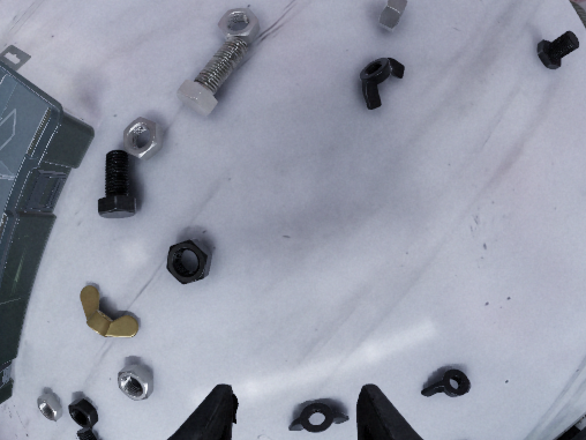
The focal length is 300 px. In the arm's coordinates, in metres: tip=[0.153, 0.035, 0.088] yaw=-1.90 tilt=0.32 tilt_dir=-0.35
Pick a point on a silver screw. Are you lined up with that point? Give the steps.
Silver screw: at (218, 64)
Where the gripper would land: (295, 322)
Error right in the image ≈ -0.044 m
Error up in the image ≈ 0.152 m
Image right, in the arm's axes = (cos(yaw), sin(yaw)) = (cos(-1.90), sin(-1.90)) = (-0.323, -0.946)
Image up, in the arm's axes = (-sin(yaw), cos(yaw)) = (0.946, -0.323)
Move = error right * image right + error up * image up = -0.044 * (-0.323, -0.946) + 0.152 * (0.946, -0.323) = (0.158, -0.007) m
New position = tip + move = (0.153, 0.035) + (0.158, -0.007) = (0.311, 0.028) m
Distance to move = sqrt(0.158^2 + (-0.007)^2) = 0.158 m
Lined up (within 0.02 m)? 0.158 >= 0.02, so no
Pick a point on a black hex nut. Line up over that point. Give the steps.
Black hex nut: at (198, 251)
Where the gripper would land: (295, 322)
Error right in the image ≈ -0.053 m
Error up in the image ≈ 0.045 m
Image right, in the arm's axes = (cos(yaw), sin(yaw)) = (cos(-1.90), sin(-1.90)) = (-0.323, -0.946)
Image up, in the arm's axes = (-sin(yaw), cos(yaw)) = (0.946, -0.323)
Move = error right * image right + error up * image up = -0.053 * (-0.323, -0.946) + 0.045 * (0.946, -0.323) = (0.060, 0.036) m
New position = tip + move = (0.153, 0.035) + (0.060, 0.036) = (0.213, 0.071) m
Distance to move = sqrt(0.060^2 + 0.036^2) = 0.070 m
Lined up before moving (within 0.02 m)? 0.070 >= 0.02, so no
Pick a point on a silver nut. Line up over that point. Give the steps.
Silver nut: at (389, 13)
Where the gripper would land: (295, 322)
Error right in the image ≈ 0.060 m
Error up in the image ≈ 0.189 m
Image right, in the arm's axes = (cos(yaw), sin(yaw)) = (cos(-1.90), sin(-1.90)) = (-0.323, -0.946)
Image up, in the arm's axes = (-sin(yaw), cos(yaw)) = (0.946, -0.323)
Move = error right * image right + error up * image up = 0.060 * (-0.323, -0.946) + 0.189 * (0.946, -0.323) = (0.159, -0.118) m
New position = tip + move = (0.153, 0.035) + (0.159, -0.118) = (0.312, -0.083) m
Distance to move = sqrt(0.159^2 + (-0.118)^2) = 0.198 m
Lined up before moving (within 0.02 m)? 0.198 >= 0.02, so no
